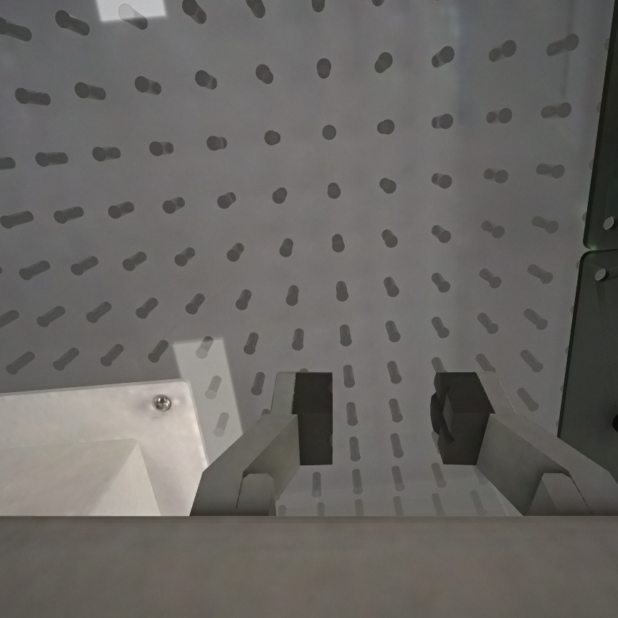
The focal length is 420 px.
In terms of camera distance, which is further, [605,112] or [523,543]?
[605,112]

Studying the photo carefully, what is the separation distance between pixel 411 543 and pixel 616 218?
19.2 cm

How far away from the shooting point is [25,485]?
21.4cm

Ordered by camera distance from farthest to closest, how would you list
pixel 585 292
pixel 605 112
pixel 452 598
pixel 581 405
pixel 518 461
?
pixel 581 405
pixel 585 292
pixel 605 112
pixel 518 461
pixel 452 598

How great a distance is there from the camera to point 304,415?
9.8 centimetres

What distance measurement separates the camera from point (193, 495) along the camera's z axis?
9.98 inches

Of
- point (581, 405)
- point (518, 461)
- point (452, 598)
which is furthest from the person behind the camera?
point (581, 405)

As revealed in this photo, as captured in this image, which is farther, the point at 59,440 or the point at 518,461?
the point at 59,440

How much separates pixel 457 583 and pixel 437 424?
0.058 meters

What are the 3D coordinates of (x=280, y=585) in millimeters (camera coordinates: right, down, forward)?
(-4, 37, 58)

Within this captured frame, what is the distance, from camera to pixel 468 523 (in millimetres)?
65

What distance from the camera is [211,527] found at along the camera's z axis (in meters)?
0.066

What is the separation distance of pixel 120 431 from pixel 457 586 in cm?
22.0

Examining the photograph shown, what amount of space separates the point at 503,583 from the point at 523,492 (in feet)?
0.137

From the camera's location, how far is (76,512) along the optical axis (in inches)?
7.64

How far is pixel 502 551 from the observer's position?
0.060 meters

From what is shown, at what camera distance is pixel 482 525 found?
6.4cm

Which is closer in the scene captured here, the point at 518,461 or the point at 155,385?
the point at 518,461

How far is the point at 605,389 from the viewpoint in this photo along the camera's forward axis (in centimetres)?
22.0

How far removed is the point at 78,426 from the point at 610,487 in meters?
0.243

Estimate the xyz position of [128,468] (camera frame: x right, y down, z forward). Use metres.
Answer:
(-0.094, 0.083, 0.228)

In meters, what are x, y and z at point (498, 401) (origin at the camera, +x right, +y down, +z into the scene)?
(0.045, 0.022, 0.098)
